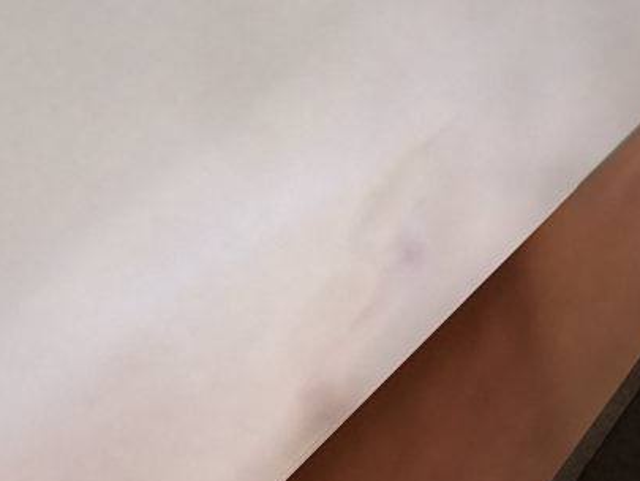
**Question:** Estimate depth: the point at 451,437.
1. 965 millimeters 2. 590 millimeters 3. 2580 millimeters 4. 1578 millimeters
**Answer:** 1.

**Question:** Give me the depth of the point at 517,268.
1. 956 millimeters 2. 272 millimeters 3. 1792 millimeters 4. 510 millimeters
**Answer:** 1.

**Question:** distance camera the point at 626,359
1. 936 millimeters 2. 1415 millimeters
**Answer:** 2.

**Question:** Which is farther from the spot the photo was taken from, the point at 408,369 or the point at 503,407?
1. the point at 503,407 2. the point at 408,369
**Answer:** 1.

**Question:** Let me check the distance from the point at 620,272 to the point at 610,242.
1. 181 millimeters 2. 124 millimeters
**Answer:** 2.

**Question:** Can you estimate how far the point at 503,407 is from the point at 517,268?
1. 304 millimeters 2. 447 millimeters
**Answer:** 1.

